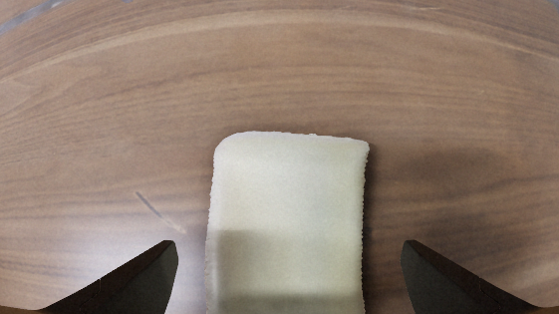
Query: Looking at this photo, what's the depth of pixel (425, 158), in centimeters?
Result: 15.2 cm
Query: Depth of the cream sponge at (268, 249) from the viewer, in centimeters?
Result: 13.1 cm
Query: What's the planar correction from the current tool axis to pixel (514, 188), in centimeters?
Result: right 14.4 cm, up 0.5 cm
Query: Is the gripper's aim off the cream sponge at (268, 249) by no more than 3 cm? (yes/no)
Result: yes
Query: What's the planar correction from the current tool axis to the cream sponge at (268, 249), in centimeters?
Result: left 0.9 cm, down 1.2 cm
